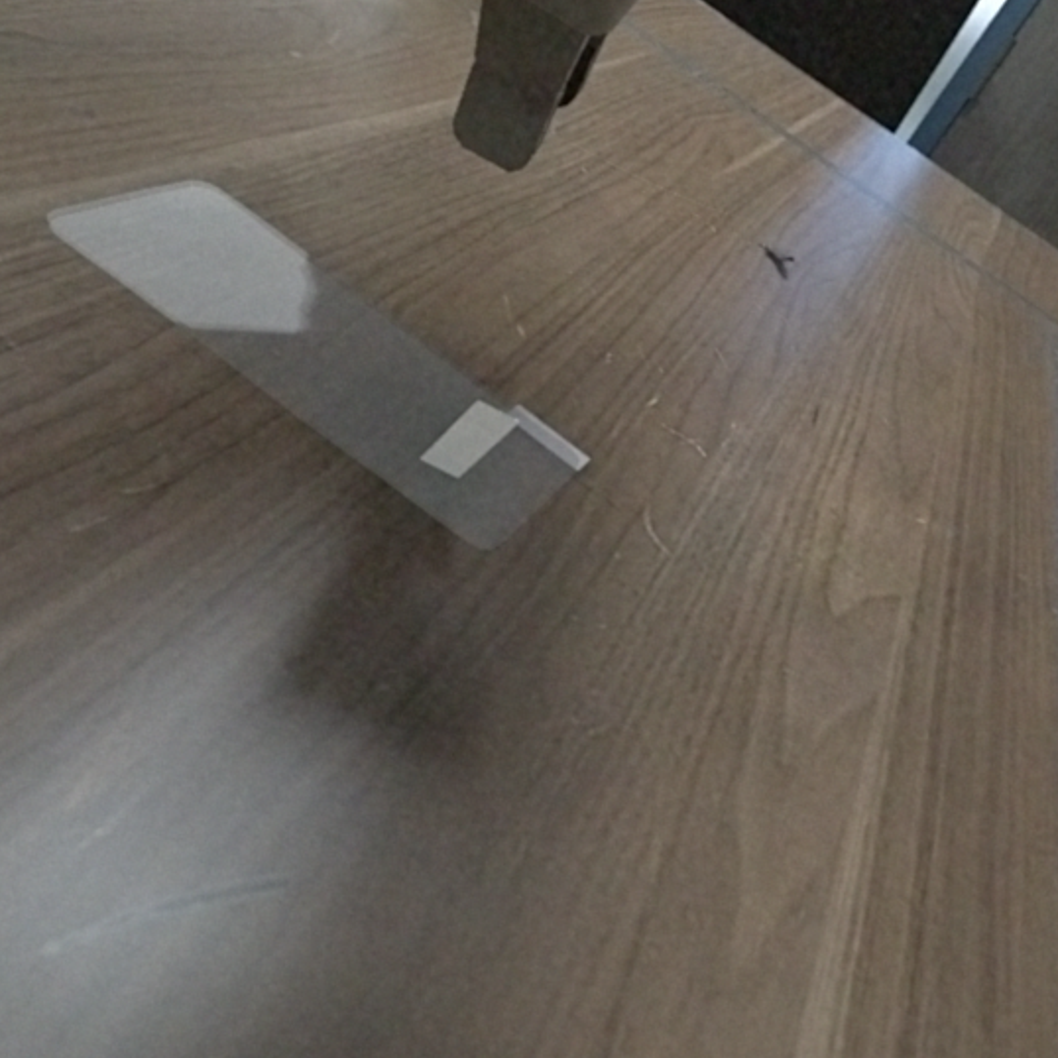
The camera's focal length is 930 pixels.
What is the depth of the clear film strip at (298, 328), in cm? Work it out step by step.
Real size ≈ 15.2 cm
Edges: (117, 194), (536, 505)
Size in the image = √((536 − 117)² + (505 − 194)²) = 522 px
Depth = focal length × real size / size in the image = 930 × 15.2 / 522 = 27.1 cm
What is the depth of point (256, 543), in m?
0.213
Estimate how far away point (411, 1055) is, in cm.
15.7
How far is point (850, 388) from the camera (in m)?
0.426
